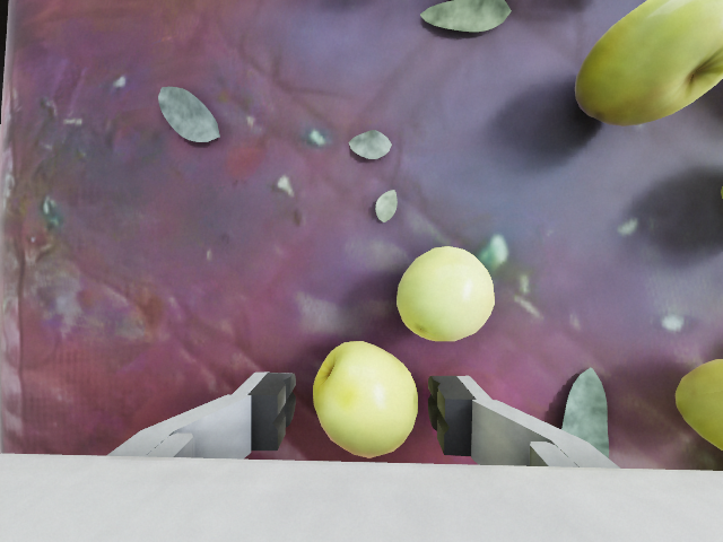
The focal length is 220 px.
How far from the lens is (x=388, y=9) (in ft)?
0.322

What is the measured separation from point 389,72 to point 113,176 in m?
0.142

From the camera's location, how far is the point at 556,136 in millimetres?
93

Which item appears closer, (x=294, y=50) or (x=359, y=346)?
(x=359, y=346)

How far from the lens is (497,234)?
95 mm

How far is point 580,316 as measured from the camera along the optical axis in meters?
0.093

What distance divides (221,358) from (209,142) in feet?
0.343

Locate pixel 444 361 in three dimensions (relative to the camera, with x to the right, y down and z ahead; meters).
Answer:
(0.037, 0.041, 0.097)

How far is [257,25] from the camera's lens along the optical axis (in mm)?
102

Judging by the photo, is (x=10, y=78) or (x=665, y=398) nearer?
(x=665, y=398)

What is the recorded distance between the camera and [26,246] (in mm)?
110

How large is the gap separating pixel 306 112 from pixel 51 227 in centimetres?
14.0

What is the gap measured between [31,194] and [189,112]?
94 mm

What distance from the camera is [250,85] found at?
10.3 cm

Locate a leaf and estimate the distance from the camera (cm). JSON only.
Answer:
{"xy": [181, 110], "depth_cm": 10.3}

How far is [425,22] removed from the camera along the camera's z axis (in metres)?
0.097

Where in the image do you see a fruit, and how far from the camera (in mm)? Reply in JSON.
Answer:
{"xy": [359, 395], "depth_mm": 65}

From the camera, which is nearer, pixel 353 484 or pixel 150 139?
pixel 353 484

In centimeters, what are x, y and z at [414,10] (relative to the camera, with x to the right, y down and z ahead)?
(2.4, -11.7, 9.7)
